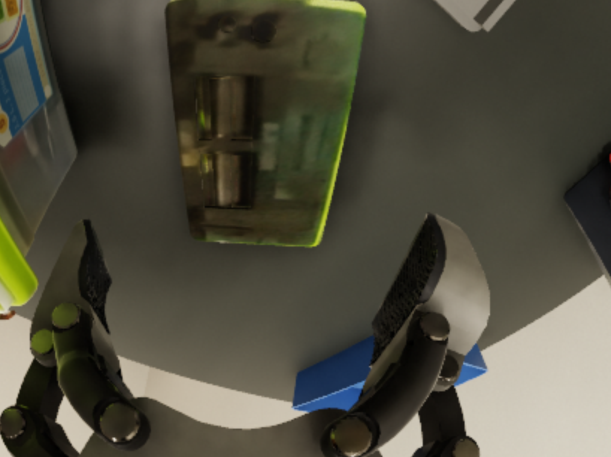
[request] Range to the surface at (263, 60)? A rough figure will do.
[reply] Around 13 centimeters
[request] Range to the flat rectangular case at (239, 127)? A rough figure will do.
[reply] Around 16 centimeters
[request] Range to the surface at (390, 67)? A rough figure will do.
[reply] Around 15 centimeters
[request] Range to the surface at (129, 353)? A rough figure will do.
[reply] Around 37 centimeters
[request] Range to the surface at (571, 96)? A rough figure will do.
[reply] Around 16 centimeters
